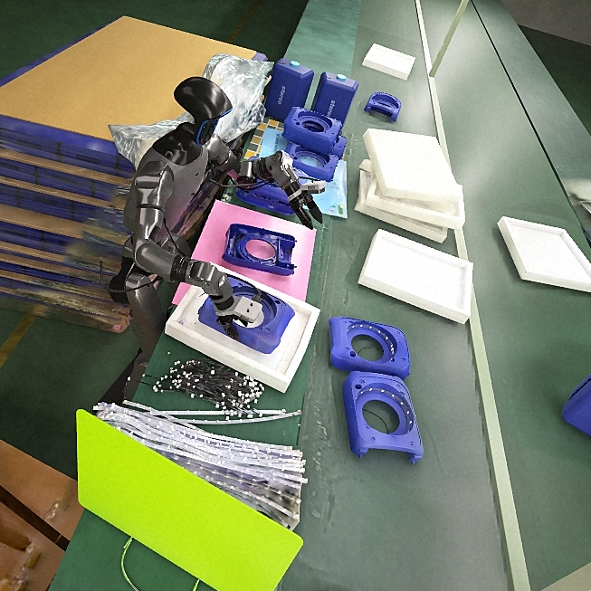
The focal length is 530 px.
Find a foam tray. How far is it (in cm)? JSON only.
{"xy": [401, 262], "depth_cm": 181.1}
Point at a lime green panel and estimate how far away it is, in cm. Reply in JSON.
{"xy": [207, 528], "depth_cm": 85.4}
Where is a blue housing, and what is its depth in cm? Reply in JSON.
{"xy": [262, 337], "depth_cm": 134.3}
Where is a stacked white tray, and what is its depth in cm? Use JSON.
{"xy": [393, 159], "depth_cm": 198.0}
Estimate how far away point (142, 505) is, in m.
0.91
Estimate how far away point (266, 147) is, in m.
2.21
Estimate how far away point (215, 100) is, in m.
1.25
